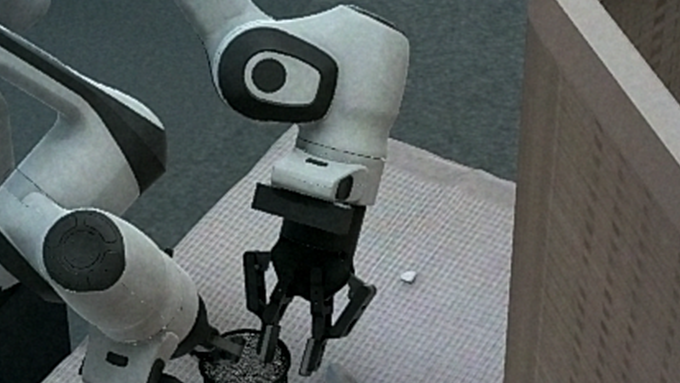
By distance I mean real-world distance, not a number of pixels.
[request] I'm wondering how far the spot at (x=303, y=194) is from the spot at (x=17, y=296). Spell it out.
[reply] two feet
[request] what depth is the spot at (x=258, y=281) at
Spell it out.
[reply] six feet
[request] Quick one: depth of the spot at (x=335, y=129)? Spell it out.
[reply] six feet
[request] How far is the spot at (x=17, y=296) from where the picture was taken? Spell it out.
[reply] seven feet
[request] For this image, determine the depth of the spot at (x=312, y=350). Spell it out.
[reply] six feet
